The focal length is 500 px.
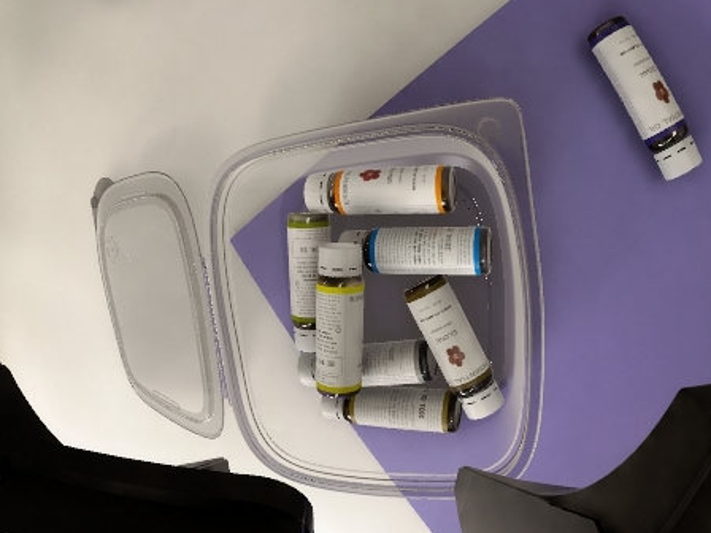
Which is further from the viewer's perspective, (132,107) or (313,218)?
(132,107)

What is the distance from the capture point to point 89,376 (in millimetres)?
406

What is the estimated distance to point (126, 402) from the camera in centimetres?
39.0

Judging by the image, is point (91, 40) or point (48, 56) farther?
point (48, 56)

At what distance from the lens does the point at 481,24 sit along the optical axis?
230 mm

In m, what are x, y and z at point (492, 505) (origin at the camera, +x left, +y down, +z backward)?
(-0.035, 0.061, -0.114)

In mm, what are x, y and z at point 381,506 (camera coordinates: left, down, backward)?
(-19, 162, -308)

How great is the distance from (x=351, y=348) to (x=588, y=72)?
0.182 m

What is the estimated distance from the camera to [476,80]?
9.35 inches

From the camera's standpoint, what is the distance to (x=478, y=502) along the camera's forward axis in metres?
0.126

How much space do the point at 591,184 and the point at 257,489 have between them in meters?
0.233

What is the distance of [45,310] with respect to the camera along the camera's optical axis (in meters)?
0.419

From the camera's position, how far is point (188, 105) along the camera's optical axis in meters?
0.310

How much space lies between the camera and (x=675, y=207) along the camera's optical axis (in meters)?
0.211

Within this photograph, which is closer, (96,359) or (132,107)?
(132,107)

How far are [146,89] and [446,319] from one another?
262mm

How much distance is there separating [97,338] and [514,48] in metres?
0.389

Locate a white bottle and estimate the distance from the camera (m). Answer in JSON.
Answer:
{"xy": [402, 254], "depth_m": 0.244}
